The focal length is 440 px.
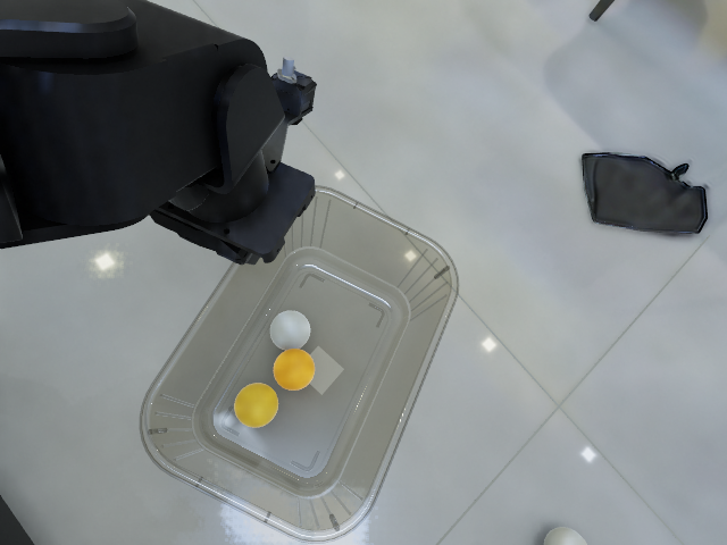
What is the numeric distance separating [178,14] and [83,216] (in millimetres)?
101

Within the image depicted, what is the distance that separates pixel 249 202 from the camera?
10.42 inches

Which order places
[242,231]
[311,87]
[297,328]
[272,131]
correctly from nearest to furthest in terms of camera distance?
1. [272,131]
2. [242,231]
3. [311,87]
4. [297,328]

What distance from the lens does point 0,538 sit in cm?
31.1

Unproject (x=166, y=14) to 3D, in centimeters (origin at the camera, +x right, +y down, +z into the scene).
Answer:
(-8.5, -11.2, 18.9)

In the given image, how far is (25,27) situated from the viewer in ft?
0.405

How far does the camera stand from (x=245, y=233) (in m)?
0.268

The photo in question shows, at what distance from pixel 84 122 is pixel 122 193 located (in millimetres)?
30

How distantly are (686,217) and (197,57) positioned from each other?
689 millimetres

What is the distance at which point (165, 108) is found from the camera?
0.163 meters

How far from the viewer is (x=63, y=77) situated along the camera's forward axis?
0.130 meters

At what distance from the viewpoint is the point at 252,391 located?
0.402 m

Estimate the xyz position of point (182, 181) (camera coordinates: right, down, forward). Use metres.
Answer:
(-0.079, -0.040, 0.191)

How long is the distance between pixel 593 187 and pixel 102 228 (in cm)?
61.6

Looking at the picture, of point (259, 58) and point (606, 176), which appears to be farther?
point (606, 176)

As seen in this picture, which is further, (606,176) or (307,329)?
(606,176)

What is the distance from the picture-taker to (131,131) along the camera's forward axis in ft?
0.501

